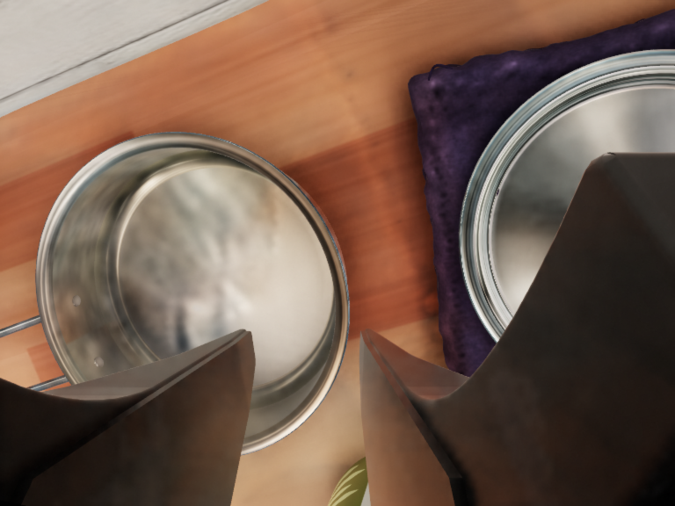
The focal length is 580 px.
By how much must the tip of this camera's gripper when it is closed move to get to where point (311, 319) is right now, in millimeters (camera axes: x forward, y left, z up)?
(54, 1, 0)

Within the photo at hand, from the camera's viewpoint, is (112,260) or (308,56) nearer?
(308,56)

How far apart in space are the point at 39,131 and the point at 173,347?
8.7cm

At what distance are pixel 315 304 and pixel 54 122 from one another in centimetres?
10.7

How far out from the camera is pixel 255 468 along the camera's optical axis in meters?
0.205

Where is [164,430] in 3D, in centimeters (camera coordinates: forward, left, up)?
(7.2, 2.1, -2.2)

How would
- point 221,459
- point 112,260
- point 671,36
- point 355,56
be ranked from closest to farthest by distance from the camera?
point 221,459 → point 671,36 → point 355,56 → point 112,260

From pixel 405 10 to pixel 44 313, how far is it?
14.0 centimetres

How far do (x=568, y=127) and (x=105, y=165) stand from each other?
12.7cm

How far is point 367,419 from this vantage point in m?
0.111

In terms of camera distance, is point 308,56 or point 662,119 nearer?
point 662,119

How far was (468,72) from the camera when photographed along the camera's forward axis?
0.511 feet

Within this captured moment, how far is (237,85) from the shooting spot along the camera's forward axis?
180 millimetres

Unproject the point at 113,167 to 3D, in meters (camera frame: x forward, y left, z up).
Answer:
(0.166, 0.064, 0.025)

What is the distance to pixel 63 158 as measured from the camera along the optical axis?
0.197 m

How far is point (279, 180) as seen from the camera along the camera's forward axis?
6.03 inches

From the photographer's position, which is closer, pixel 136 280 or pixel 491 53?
pixel 491 53

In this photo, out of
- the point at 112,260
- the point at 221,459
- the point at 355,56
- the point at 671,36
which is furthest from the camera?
the point at 112,260

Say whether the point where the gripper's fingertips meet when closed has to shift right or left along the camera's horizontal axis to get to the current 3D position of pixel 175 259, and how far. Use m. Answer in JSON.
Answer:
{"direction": "left", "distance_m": 0.047}

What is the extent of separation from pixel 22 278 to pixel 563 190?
18.4cm

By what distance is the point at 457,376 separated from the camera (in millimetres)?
77

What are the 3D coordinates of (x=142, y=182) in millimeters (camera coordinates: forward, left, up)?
(190, 64, 23)

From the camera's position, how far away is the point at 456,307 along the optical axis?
0.552 feet

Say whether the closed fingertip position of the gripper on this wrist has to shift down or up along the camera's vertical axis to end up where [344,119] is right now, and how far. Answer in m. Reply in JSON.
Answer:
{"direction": "up", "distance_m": 0.062}

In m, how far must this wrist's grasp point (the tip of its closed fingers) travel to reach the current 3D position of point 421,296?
0.058

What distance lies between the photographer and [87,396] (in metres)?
0.062

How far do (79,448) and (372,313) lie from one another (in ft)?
0.457
